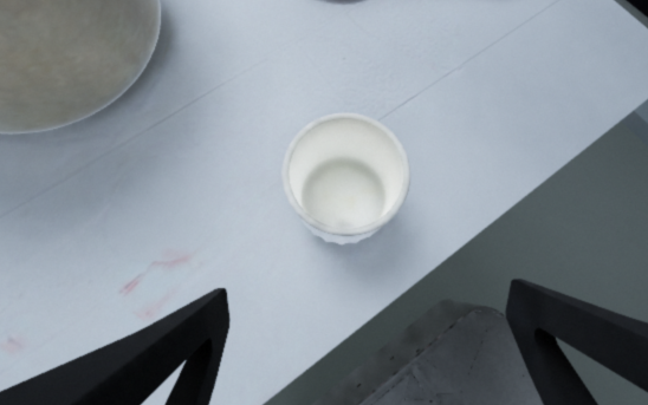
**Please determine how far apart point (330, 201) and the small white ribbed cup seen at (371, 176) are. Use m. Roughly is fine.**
0.03 m

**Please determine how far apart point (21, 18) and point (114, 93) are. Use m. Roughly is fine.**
0.07 m

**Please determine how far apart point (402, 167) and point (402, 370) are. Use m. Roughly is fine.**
0.54 m

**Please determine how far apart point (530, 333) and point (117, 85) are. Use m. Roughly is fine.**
0.26 m

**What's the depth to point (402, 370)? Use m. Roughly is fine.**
0.59 m

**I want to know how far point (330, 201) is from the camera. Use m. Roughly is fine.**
0.22 m

